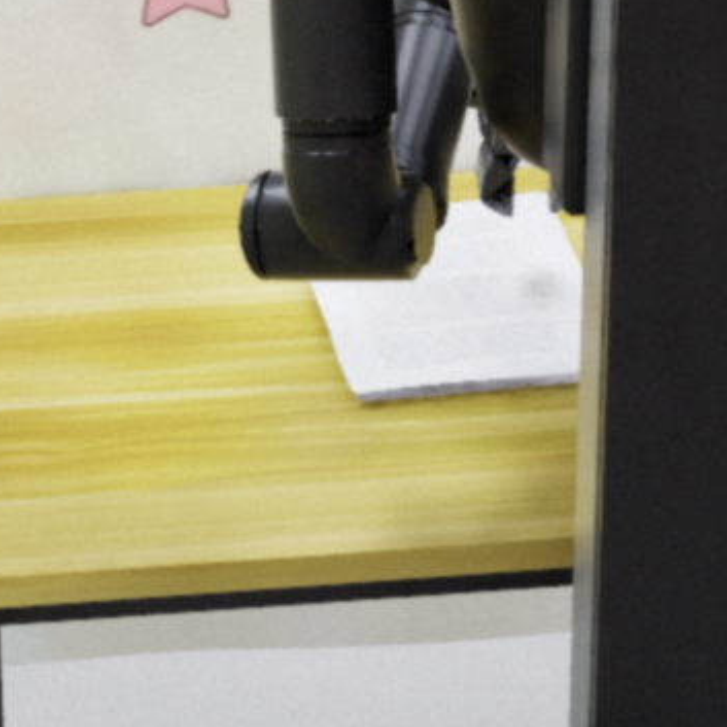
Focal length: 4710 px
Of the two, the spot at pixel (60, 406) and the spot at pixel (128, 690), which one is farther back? The spot at pixel (128, 690)
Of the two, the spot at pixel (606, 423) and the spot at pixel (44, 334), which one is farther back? The spot at pixel (44, 334)
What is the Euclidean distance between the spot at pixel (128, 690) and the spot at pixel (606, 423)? 150 cm
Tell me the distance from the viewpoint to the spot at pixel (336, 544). 337 cm
